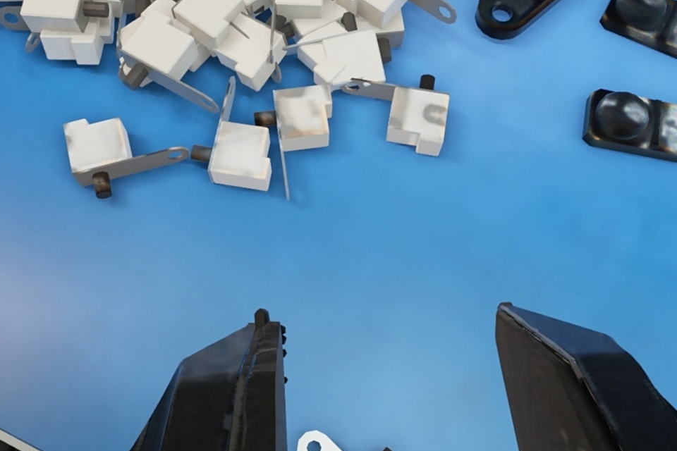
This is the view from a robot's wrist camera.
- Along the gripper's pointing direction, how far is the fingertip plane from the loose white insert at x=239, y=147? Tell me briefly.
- The loose white insert at x=239, y=147: 12.6 centimeters.
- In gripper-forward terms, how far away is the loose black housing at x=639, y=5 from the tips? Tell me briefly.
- Something like 16.2 centimeters.
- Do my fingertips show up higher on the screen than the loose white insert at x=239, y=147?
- No.
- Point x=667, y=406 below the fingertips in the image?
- Yes.
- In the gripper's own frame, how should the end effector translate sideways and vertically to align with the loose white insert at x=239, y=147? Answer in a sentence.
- To center the loose white insert at x=239, y=147 on the tool axis, the gripper moves 3.3 centimeters to the left and 1.8 centimeters down.
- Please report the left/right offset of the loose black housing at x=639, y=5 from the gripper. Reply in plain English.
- Roughly 10.3 centimeters to the right for the loose black housing at x=639, y=5.
